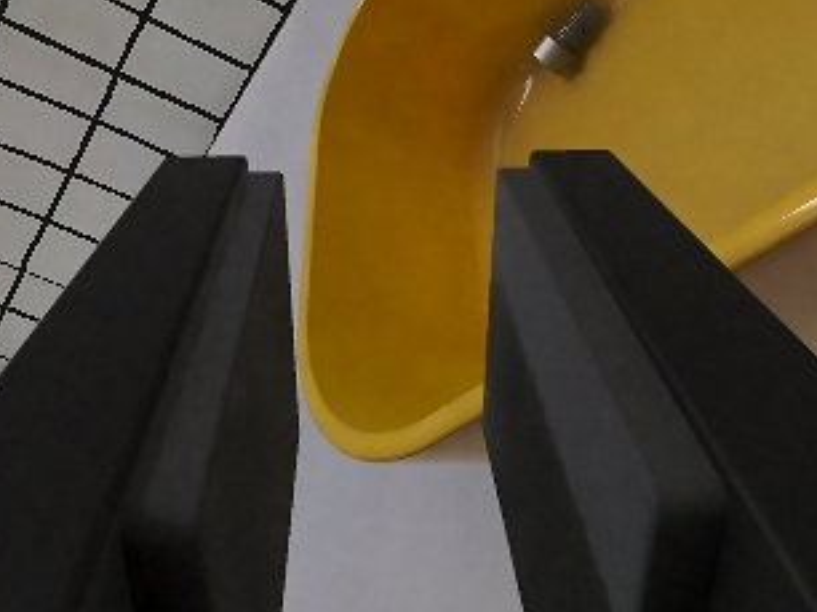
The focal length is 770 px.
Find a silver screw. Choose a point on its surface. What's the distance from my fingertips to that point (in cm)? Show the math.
Where the fingertips would meet: pixel (390, 309), depth ≈ 6.7 cm
Silver screw: pixel (588, 14), depth ≈ 23.3 cm
Ahead = object depth − fingertip depth = 23.3 − 6.7 = 16.6 cm
Right of the fingertips ≈ 5.9 cm
Down from the fingertips ≈ -6.5 cm
Distance = √(ahead² + right² + down²) = √(16.6² + 5.9² + (-6.5)²) = 18.8 cm
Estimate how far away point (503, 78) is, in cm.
26.0
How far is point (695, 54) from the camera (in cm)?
19.9
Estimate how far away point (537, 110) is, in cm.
24.9
